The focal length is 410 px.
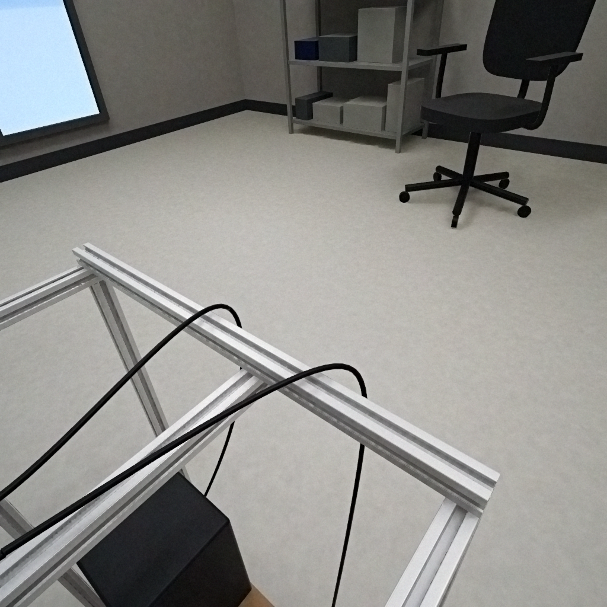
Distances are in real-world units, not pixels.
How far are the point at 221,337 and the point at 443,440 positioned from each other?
91.6cm

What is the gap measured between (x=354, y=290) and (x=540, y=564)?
1.012 metres

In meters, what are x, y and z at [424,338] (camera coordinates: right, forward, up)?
(0.403, 1.379, -0.118)

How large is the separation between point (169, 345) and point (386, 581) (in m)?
0.953

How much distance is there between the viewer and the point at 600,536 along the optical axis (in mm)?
868

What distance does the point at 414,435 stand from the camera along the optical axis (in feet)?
0.816

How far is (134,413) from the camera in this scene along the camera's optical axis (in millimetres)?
1191

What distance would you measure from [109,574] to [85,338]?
1.091 metres

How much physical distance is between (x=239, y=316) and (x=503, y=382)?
89.9 cm

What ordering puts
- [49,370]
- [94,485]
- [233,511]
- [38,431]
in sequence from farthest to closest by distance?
1. [49,370]
2. [38,431]
3. [94,485]
4. [233,511]

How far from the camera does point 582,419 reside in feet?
3.605

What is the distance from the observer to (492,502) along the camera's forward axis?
93.6 cm

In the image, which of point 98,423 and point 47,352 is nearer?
point 98,423

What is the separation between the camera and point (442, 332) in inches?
55.01

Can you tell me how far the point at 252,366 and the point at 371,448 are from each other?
0.366 ft

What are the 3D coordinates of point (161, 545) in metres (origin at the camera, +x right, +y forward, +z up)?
(-0.195, 0.567, -0.332)

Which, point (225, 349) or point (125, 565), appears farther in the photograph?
point (125, 565)

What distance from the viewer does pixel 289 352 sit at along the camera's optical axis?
135.7 cm

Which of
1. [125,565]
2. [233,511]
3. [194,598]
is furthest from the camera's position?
[233,511]

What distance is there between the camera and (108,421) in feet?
3.852

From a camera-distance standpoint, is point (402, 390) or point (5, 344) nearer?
point (402, 390)

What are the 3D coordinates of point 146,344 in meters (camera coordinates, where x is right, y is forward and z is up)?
(-0.543, 1.426, -0.142)

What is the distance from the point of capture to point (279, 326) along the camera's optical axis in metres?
1.466
